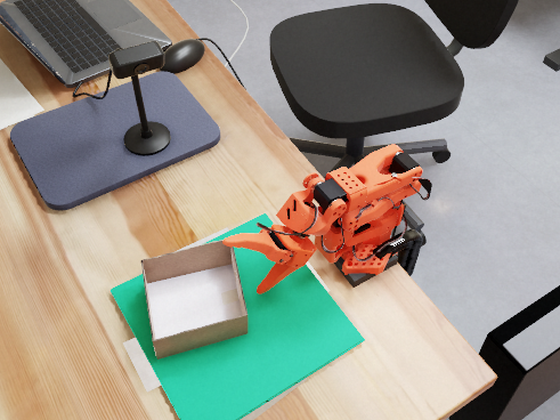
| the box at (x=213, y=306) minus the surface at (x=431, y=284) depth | -89 centimeters |
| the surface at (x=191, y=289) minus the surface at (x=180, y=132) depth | -19 centimeters |
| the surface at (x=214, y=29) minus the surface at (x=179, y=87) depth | 141 centimeters |
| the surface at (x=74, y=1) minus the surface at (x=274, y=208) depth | 31 centimeters |
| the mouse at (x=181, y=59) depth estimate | 118 centimeters |
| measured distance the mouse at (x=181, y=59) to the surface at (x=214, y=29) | 145 centimeters |
